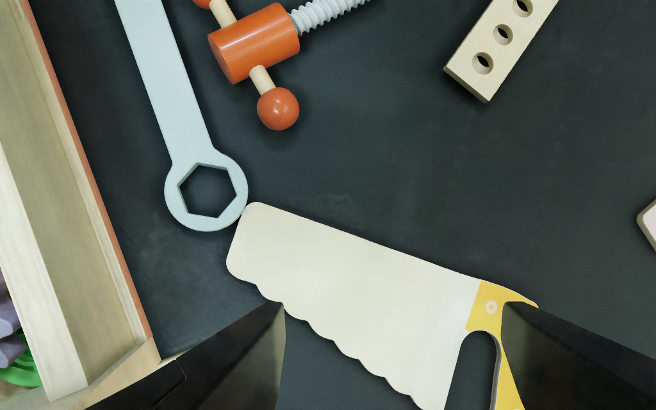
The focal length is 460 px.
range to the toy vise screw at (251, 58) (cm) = 21
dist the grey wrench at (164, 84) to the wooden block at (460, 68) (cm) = 15
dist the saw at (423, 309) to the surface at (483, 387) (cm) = 6
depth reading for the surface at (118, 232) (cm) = 21
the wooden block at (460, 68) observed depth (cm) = 24
